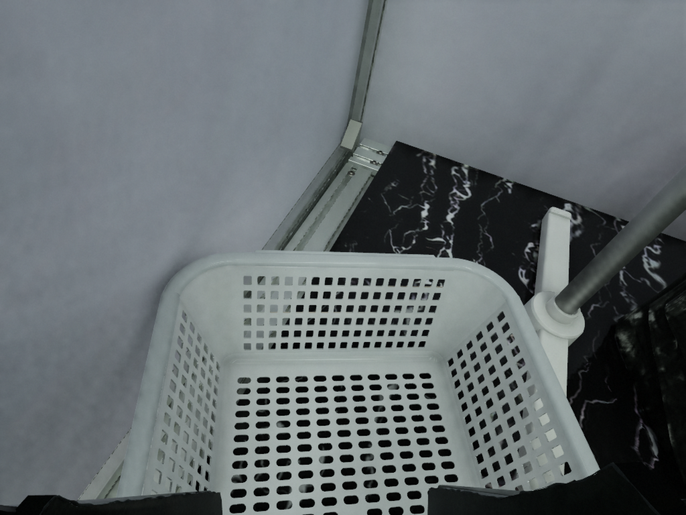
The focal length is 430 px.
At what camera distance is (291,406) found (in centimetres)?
35.0

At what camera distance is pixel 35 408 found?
8.78 inches

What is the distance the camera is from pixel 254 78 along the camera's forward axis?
320 mm

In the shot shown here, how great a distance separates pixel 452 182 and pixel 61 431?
526 mm

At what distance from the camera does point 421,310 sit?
447 millimetres

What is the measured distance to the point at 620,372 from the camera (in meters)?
0.43

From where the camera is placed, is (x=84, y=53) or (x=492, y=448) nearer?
(x=84, y=53)

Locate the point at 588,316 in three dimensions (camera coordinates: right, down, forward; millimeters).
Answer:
(272, 65, 478)

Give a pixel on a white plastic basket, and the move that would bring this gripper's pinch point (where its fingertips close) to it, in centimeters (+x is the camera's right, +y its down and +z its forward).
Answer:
(466, 295), offset (10.7, -1.7, 26.9)

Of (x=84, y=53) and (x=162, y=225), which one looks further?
(x=162, y=225)

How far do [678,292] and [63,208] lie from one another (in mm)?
490

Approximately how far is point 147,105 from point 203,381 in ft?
0.63

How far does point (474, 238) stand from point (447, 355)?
0.20 meters

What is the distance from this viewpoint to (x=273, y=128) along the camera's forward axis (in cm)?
38.7

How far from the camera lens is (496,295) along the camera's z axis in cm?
34.6

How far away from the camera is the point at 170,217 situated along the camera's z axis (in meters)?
0.28

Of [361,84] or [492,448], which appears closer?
[492,448]

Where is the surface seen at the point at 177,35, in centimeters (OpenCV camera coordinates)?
(-8.6, -11.5, 22.4)
